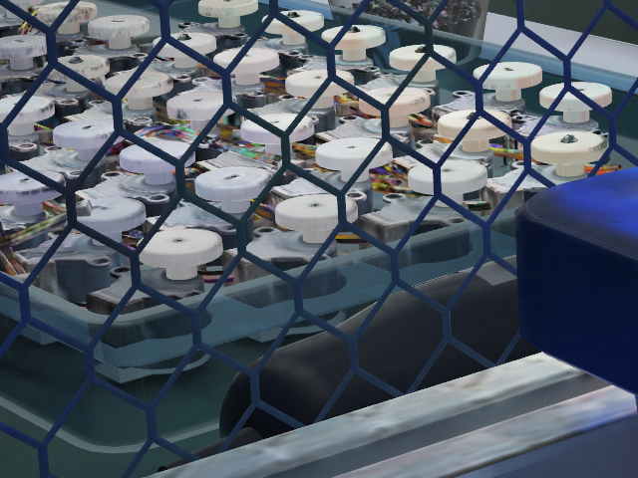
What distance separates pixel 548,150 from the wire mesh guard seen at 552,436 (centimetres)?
Roughly 28.3 cm in a straight line.
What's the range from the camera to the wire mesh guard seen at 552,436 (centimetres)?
It's roughly 43.7 cm from the lens.
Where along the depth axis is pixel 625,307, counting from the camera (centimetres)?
That's 39.6 cm.
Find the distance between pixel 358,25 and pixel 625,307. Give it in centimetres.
Best guess: 49.4 cm.
